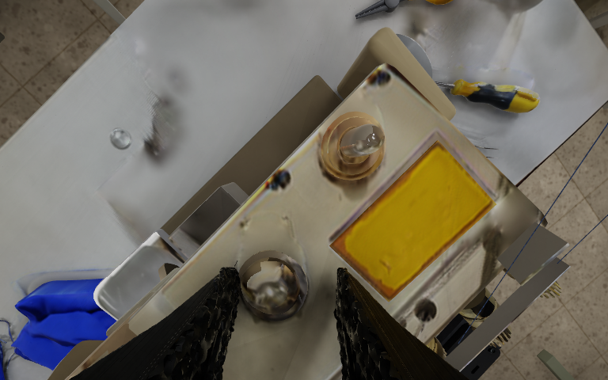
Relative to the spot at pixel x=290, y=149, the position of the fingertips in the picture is lower.
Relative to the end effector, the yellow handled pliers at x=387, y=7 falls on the right.
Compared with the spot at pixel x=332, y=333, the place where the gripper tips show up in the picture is higher.
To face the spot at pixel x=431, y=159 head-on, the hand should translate 2 inches to the right and 2 inches up.
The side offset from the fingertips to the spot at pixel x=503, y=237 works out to 4 inches to the right.
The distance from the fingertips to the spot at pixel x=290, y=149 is 9 inches.
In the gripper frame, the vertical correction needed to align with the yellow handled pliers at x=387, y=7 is 6 inches up.
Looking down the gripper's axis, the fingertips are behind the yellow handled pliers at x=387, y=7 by 11 inches.
